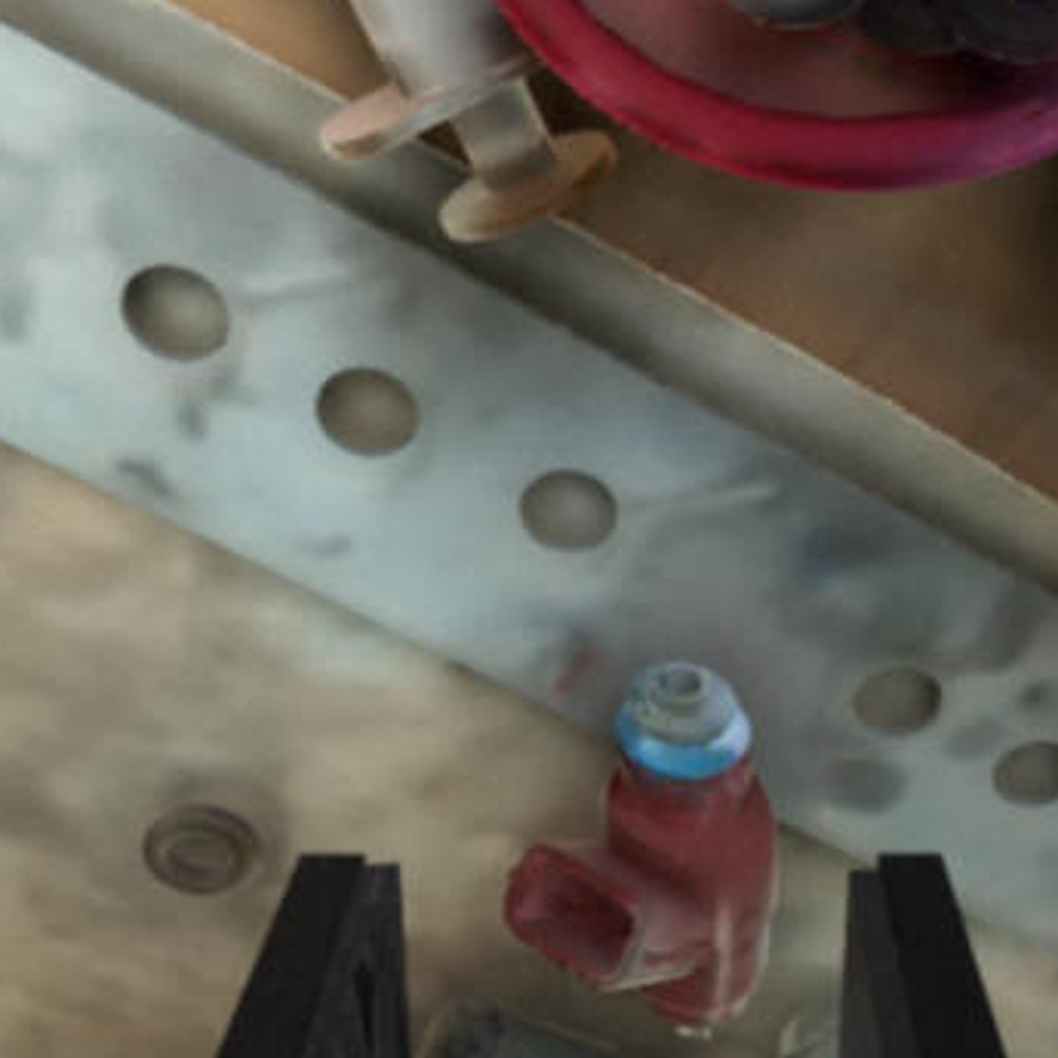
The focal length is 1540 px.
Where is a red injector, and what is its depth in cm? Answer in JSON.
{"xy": [696, 942], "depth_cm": 16.7}
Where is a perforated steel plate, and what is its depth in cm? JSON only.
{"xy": [413, 527], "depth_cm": 16.3}
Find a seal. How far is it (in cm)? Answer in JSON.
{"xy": [979, 7], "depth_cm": 10.1}
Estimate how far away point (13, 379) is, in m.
0.154
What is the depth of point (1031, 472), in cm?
16.6
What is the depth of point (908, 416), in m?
0.161
